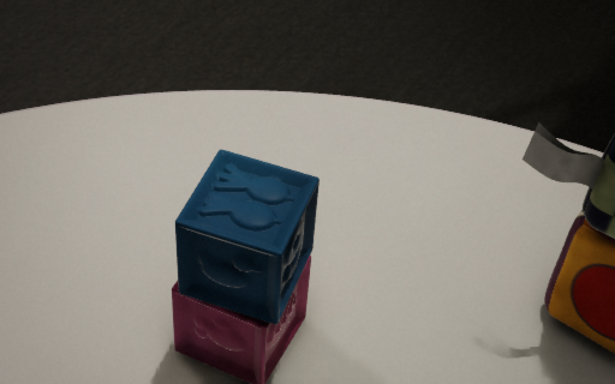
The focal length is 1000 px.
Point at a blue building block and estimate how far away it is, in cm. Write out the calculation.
Pixel: (257, 231)
Endpoints: (221, 307), (267, 162)
Size in pixels = √((267 − 221)² + (307 − 162)²) = 152 px
Physical size ≈ 7.5 cm
Distance = focal length × physical size ÷ size in pixels = 1000 × 7.5 ÷ 152 = 49.3 cm
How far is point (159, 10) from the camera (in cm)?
201.4
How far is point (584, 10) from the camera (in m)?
2.092
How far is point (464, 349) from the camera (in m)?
0.555
